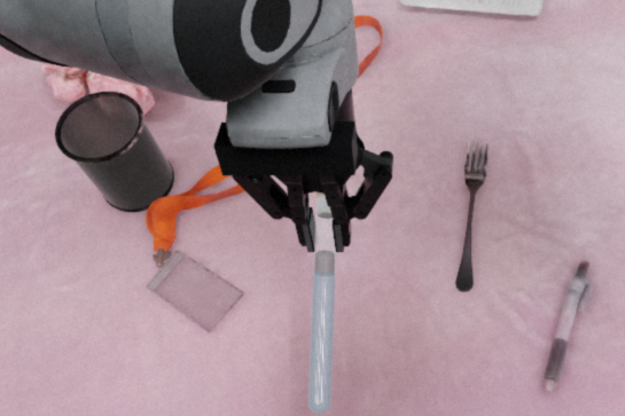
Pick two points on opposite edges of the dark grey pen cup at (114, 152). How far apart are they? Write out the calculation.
Real span ≈ 8.3 cm
Edges: (88, 177), (146, 124)
Span in pixels = √((146 − 88)² + (177 − 124)²) = 79 px
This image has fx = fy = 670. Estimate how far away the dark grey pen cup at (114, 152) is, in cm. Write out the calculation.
Distance from the camera = focal length × real span ÷ span in pixels = 670 × 8.3 ÷ 79 = 70.4 cm
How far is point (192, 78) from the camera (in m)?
0.334
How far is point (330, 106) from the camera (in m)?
0.428
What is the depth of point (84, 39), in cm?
34.2
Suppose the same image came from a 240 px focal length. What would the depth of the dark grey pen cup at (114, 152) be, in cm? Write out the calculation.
Distance from the camera = focal length × real span ÷ span in pixels = 240 × 8.3 ÷ 79 = 25.2 cm
